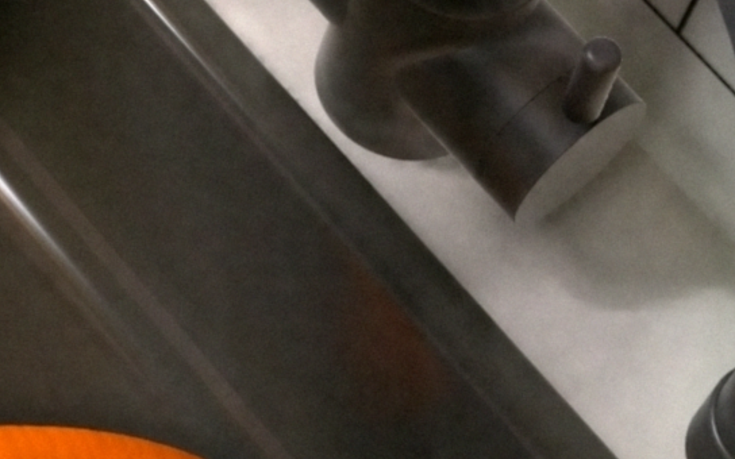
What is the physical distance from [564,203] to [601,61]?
2.42 inches

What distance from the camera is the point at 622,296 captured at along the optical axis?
0.463 metres

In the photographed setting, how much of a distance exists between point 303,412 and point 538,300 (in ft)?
0.183

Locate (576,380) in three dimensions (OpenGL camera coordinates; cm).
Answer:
(3.8, -2.7, -45.3)

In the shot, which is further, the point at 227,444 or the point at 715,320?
the point at 227,444

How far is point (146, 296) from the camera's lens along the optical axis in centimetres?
50.6

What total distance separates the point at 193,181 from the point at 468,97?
0.227ft

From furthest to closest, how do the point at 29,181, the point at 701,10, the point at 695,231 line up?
1. the point at 29,181
2. the point at 695,231
3. the point at 701,10

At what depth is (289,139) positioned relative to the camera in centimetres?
46.1

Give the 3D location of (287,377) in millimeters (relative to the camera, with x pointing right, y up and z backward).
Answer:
(-16, -29, -485)

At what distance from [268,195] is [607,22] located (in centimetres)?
7.1

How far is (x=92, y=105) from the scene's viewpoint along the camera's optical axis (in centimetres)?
49.6

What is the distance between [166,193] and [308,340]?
42 mm

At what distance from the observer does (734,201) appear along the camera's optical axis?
0.466 metres

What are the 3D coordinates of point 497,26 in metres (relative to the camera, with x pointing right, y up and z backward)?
(0.023, 0.035, -0.433)

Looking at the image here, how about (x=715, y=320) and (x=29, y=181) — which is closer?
(x=715, y=320)

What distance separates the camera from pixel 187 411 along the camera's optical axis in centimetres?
50.2

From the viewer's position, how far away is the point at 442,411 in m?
0.454

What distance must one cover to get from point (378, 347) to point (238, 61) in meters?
0.060

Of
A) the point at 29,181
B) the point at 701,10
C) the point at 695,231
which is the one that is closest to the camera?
the point at 701,10

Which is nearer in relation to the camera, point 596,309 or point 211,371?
point 596,309

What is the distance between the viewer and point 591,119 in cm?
43.0

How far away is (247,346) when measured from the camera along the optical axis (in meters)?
0.491
